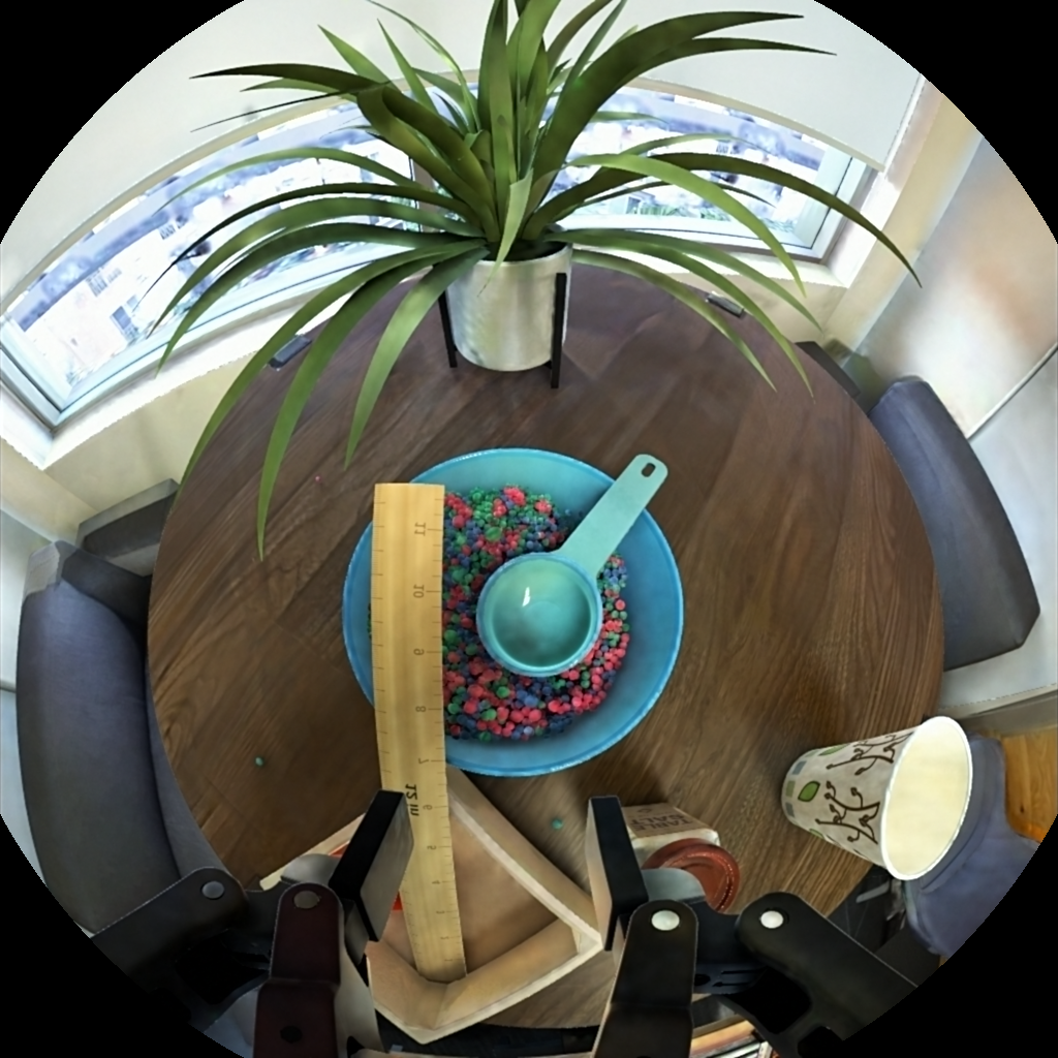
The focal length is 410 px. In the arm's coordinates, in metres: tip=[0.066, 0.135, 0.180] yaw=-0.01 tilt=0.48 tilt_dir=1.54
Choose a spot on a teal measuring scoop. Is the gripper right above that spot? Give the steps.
Teal measuring scoop: pixel (528, 608)
Where the gripper would land: (512, 761)
Offset right in the image ≈ 0.009 m
Offset up in the image ≈ 0.088 m
Image right, in the arm's axes = (cos(yaw), sin(yaw)) = (cos(-0.01), sin(-0.01)) = (1.000, -0.010)
Image up, in the arm's axes = (-sin(yaw), cos(yaw)) = (0.010, 1.000)
Move = offset right * image right + offset up * image up = 0.009 * (1.000, -0.010) + 0.088 * (0.010, 1.000) = (0.010, 0.088) m
New position = tip + move = (0.066, 0.135) + (0.010, 0.088) = (0.076, 0.223) m
Distance to move = sqrt(0.010^2 + 0.088^2) = 0.089 m
Lined up (within 0.02 m)? 0.089 >= 0.02, so no
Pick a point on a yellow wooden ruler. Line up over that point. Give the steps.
Yellow wooden ruler: pixel (438, 948)
Where the gripper would land: (512, 761)
Offset right in the image ≈ -0.041 m
Offset up in the image ≈ -0.124 m
Image right, in the arm's axes = (cos(yaw), sin(yaw)) = (cos(-0.01), sin(-0.01)) = (1.000, -0.010)
Image up, in the arm's axes = (-sin(yaw), cos(yaw)) = (0.010, 1.000)
Move = offset right * image right + offset up * image up = -0.041 * (1.000, -0.010) + (-0.124) * (0.010, 1.000) = (-0.042, -0.124) m
New position = tip + move = (0.066, 0.135) + (-0.042, -0.124) = (0.024, 0.011) m
Distance to move = sqrt((-0.042)^2 + (-0.124)^2) = 0.131 m
Lined up before moving (within 0.02 m)? 0.131 >= 0.02, so no
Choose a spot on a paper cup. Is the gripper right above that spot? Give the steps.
Paper cup: pixel (912, 794)
Where the gripper would land: (512, 761)
Offset right in the image ≈ 0.247 m
Offset up in the image ≈ -0.058 m
Image right, in the arm's axes = (cos(yaw), sin(yaw)) = (cos(-0.01), sin(-0.01)) = (1.000, -0.010)
Image up, in the arm's axes = (-sin(yaw), cos(yaw)) = (0.010, 1.000)
Move = offset right * image right + offset up * image up = 0.247 * (1.000, -0.010) + (-0.058) * (0.010, 1.000) = (0.246, -0.060) m
New position = tip + move = (0.066, 0.135) + (0.246, -0.060) = (0.312, 0.075) m
Distance to move = sqrt(0.246^2 + (-0.060)^2) = 0.253 m
Lined up (within 0.02 m)? 0.253 >= 0.02, so no
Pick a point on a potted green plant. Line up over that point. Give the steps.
Potted green plant: pixel (492, 275)
Where the gripper would land: (512, 761)
Offset right in the image ≈ -0.006 m
Offset up in the image ≈ 0.163 m
Image right, in the arm's axes = (cos(yaw), sin(yaw)) = (cos(-0.01), sin(-0.01)) = (1.000, -0.010)
Image up, in the arm's axes = (-sin(yaw), cos(yaw)) = (0.010, 1.000)
Move = offset right * image right + offset up * image up = -0.006 * (1.000, -0.010) + 0.163 * (0.010, 1.000) = (-0.004, 0.163) m
New position = tip + move = (0.066, 0.135) + (-0.004, 0.163) = (0.062, 0.298) m
Distance to move = sqrt((-0.004)^2 + 0.163^2) = 0.163 m
Lined up before moving (within 0.02 m)? 0.163 >= 0.02, so no
